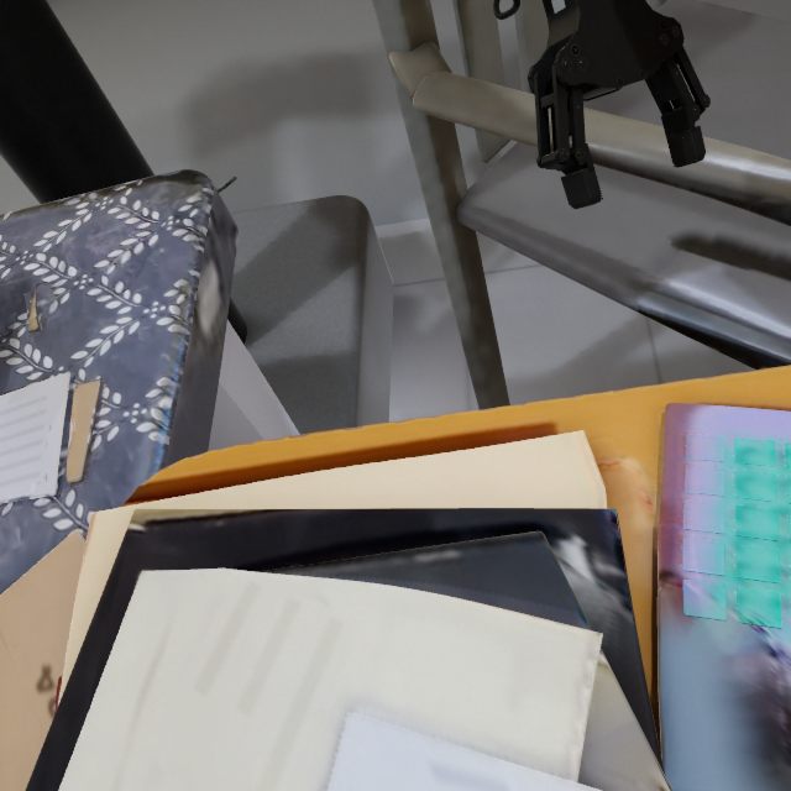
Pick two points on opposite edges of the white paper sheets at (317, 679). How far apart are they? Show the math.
Actual span ≈ 16.4 cm
Endpoints: (100, 679), (594, 679)
Apparent span = 594 - 100 = 494 px
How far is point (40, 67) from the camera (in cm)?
73.3
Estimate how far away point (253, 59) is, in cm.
203.8
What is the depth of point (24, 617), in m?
0.40
